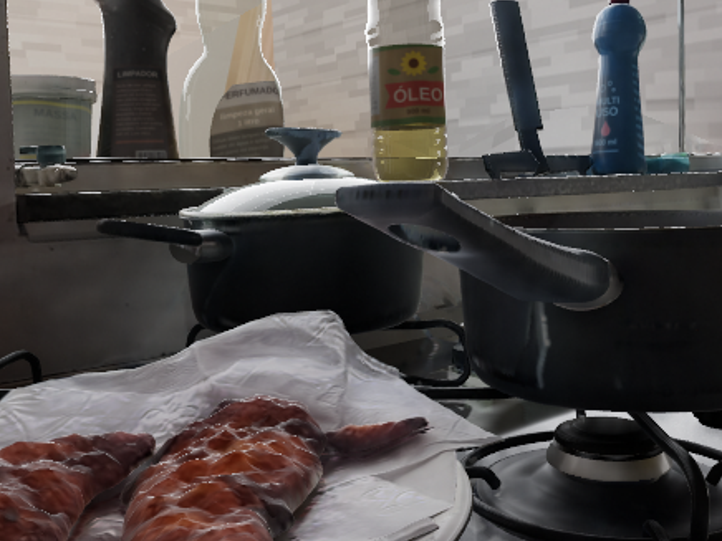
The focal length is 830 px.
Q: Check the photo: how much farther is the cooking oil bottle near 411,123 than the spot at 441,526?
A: Approximately 60.4 centimetres
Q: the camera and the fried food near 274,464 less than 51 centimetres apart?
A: Yes
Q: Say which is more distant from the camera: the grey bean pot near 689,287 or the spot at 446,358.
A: The spot at 446,358
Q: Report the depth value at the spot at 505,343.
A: Approximately 35.1 centimetres
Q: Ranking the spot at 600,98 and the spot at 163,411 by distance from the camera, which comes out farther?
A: The spot at 600,98
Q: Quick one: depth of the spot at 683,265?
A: Approximately 31.0 centimetres
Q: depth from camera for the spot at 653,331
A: Approximately 31.8 centimetres
